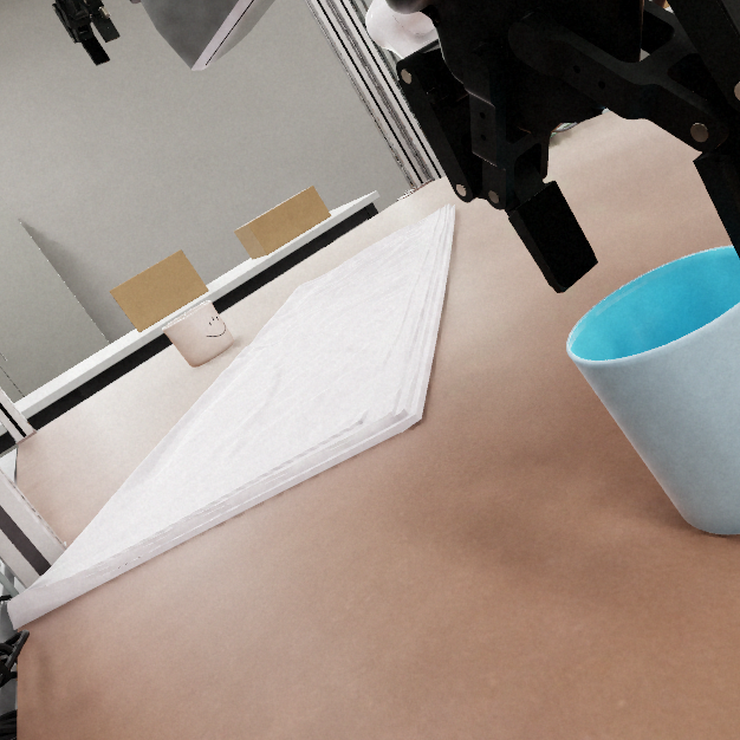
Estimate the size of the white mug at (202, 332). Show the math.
Real size: about 8.7 cm
Endpoints: (177, 349), (223, 320)
Size in pixels = sqrt((223 - 177)^2 + (349 - 320)^2) = 54 px
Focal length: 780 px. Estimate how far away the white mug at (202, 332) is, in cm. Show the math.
Depth = focal length * real size / size in pixels = 780 * 8.7 / 54 = 125.7 cm
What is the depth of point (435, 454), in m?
0.469
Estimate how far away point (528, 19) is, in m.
0.222
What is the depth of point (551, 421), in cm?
42.7
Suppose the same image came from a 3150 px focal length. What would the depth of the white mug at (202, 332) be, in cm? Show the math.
Depth = focal length * real size / size in pixels = 3150 * 8.7 / 54 = 507.5 cm
